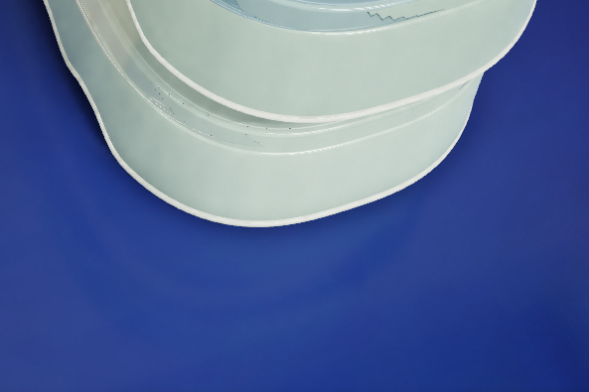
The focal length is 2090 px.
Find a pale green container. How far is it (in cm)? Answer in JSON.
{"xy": [206, 93], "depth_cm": 40.0}
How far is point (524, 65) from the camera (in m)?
0.478
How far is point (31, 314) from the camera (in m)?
0.432
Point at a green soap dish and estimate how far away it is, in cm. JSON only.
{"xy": [350, 79], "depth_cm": 39.3}
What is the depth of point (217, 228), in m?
0.447
